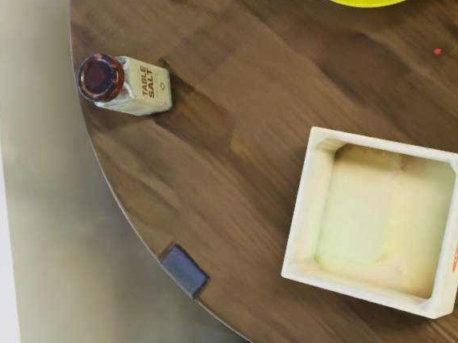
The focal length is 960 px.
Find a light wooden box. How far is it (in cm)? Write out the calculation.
Position in the image: (396, 236)
Opposite edges: (365, 299), (397, 142)
Size in pixels = √((397 − 365)² + (299 − 142)²) = 160 px
Real size ≈ 13.0 cm
Depth = focal length × real size ÷ size in pixels = 960 × 13.0 ÷ 160 = 78.0 cm
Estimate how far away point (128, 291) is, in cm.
154.4
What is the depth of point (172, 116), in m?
0.960
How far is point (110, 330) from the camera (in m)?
1.469
